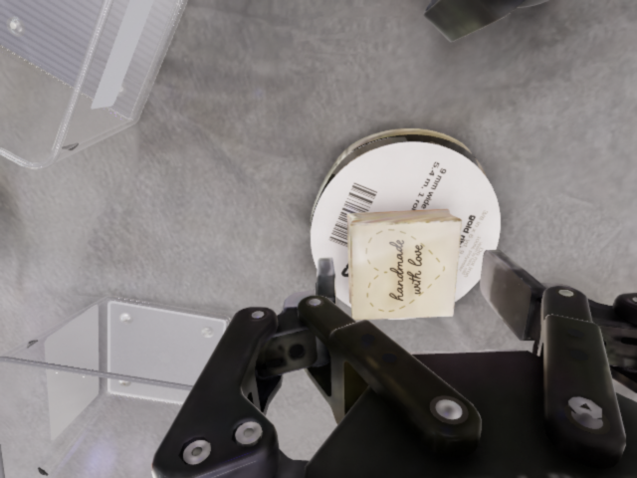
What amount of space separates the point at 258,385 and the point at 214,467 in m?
0.050

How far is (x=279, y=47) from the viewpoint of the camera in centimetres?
17.5

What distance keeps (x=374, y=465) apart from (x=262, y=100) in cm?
16.9

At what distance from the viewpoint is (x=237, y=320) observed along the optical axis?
109 mm

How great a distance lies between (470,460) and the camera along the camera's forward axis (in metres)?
0.065

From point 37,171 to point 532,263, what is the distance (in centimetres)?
29.4

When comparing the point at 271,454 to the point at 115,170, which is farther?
the point at 115,170

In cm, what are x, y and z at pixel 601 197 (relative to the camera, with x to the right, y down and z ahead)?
(16.2, -2.4, 20.3)

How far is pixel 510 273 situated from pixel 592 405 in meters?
0.075

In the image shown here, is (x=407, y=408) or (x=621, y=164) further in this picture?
(x=621, y=164)

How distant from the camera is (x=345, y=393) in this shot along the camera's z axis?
0.097m

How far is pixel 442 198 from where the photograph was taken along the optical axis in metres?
0.180

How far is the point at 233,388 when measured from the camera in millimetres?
82

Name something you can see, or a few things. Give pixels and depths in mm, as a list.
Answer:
- small tan wooden block (412, 249): 164 mm

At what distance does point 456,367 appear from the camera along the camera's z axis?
8.8 cm

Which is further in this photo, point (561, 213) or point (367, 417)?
point (561, 213)

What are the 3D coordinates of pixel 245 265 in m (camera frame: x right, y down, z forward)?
(-0.044, 0.016, 0.214)

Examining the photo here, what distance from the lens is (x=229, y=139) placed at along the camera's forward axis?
0.188 m
